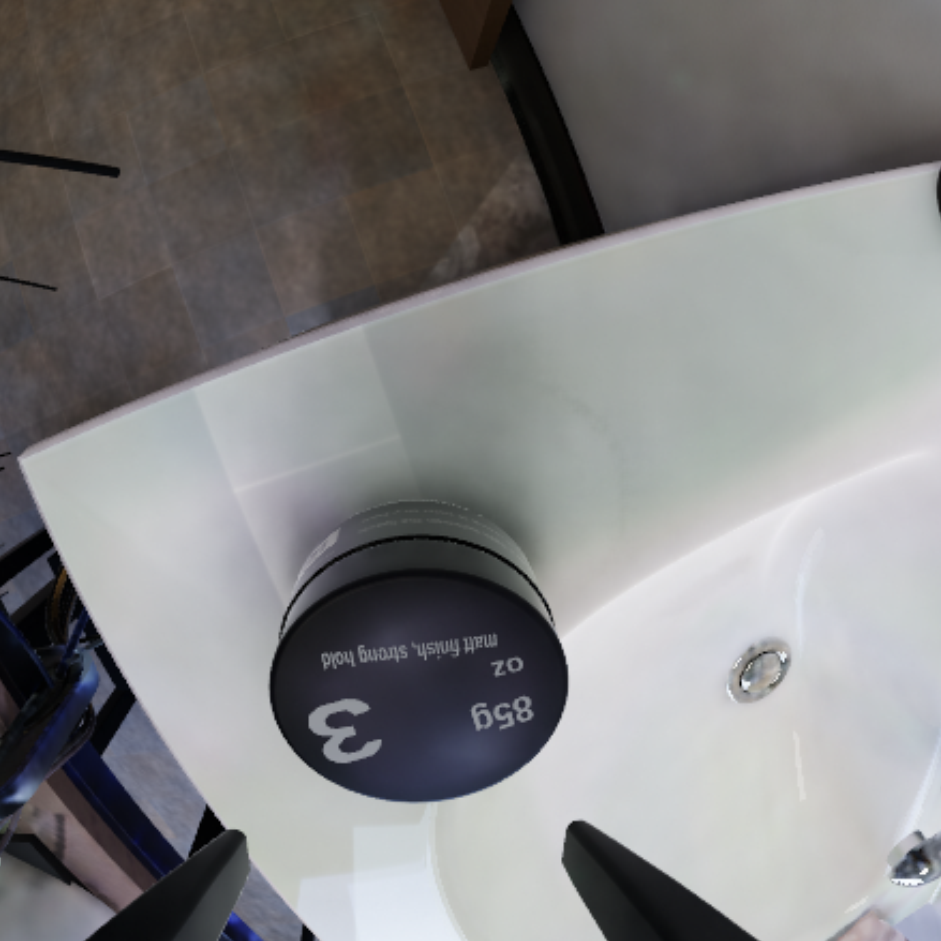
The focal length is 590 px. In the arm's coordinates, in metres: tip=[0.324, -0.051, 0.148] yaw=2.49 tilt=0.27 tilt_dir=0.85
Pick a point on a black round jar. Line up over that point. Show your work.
Black round jar: at (444, 521)
Spot straight below the gripper: (406, 717)
Error right in the image ~ 0.008 m
Error up in the image ~ 0.078 m
Image right, in the arm's axes = (cos(yaw), sin(yaw)) = (cos(2.49), sin(2.49)) = (-0.795, 0.606)
Image up, in the arm's axes = (-sin(yaw), cos(yaw)) = (-0.606, -0.795)
Move = error right * image right + error up * image up = 0.008 * (-0.795, 0.606) + 0.078 * (-0.606, -0.795) = (-0.054, -0.057) m
Goal = tip + move = (0.324, -0.051) + (-0.054, -0.057) = (0.270, -0.108) m
Length of the move = sqrt((-0.054)**2 + (-0.057)**2) = 0.079 m
Lined up to begin with (within 0.02 m)? 0.079 >= 0.02, so no
